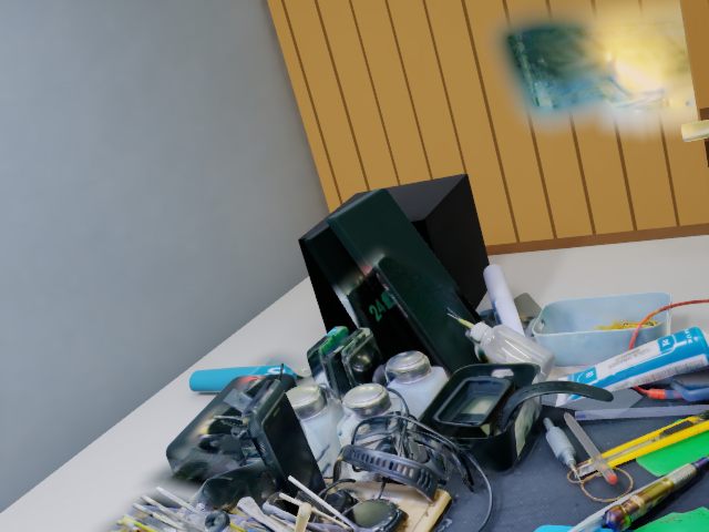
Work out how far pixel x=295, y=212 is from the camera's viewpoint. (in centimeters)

142.1 cm

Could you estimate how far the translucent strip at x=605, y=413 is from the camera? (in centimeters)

73.9 cm

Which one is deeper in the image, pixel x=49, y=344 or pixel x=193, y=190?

Pixel x=193, y=190

